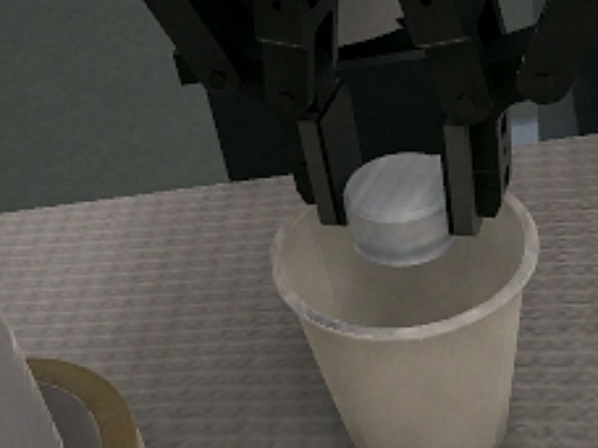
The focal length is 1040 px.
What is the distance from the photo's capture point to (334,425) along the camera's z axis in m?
0.36

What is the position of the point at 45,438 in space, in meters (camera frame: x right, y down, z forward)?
(-0.072, 0.061, 0.289)

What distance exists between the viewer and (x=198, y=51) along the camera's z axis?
271 millimetres

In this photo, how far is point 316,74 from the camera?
27.4 cm

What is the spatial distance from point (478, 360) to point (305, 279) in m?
0.06

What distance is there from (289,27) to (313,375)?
6.47 inches

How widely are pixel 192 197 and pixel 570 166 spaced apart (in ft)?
0.55

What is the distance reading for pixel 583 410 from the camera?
34.7 cm

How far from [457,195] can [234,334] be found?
155 mm

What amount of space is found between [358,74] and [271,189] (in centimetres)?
11.3

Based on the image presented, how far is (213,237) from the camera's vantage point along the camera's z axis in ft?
1.50

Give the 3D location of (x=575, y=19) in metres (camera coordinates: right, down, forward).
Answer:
(0.059, -0.044, 0.231)

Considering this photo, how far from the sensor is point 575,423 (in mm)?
343

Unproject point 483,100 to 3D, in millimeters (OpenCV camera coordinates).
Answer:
(43, -29, 252)

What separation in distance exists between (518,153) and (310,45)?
0.743ft

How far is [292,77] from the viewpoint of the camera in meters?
0.27

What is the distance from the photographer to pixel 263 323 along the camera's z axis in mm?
406

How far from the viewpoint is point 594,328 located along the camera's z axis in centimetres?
37.5
